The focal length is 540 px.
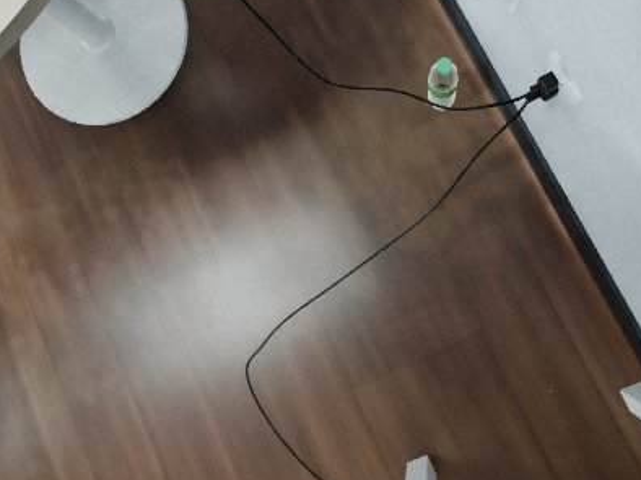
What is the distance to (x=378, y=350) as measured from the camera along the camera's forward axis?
4.172 feet

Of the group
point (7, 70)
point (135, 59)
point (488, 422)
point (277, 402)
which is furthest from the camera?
point (7, 70)

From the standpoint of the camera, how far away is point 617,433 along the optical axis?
3.824ft

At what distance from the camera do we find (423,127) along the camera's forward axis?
4.173ft

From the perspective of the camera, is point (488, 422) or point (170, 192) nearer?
point (488, 422)

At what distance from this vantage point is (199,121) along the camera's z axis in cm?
138.2

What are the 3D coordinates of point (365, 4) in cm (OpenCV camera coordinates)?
(11.2, -59.2, 131.2)

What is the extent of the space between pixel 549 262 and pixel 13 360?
135.8 centimetres

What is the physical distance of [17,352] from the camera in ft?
4.749

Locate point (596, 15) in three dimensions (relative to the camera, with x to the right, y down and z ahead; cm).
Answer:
(34.4, -28.0, 63.9)

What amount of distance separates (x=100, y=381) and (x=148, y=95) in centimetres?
73.7

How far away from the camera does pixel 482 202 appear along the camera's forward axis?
48.78 inches

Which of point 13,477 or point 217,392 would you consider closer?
point 217,392

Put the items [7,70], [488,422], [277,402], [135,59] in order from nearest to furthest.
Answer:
[488,422]
[277,402]
[135,59]
[7,70]

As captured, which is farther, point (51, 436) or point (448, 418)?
point (51, 436)

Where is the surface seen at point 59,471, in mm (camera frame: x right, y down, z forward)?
(-649, 574, 1410)

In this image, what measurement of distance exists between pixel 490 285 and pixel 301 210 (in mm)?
482

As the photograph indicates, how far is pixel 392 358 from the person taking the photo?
1264mm

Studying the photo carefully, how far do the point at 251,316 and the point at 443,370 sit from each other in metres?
0.475

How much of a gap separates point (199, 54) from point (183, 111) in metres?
0.155

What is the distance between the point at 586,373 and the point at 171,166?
3.633 ft

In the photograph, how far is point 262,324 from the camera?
1327 millimetres

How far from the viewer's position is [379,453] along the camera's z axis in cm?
126.2
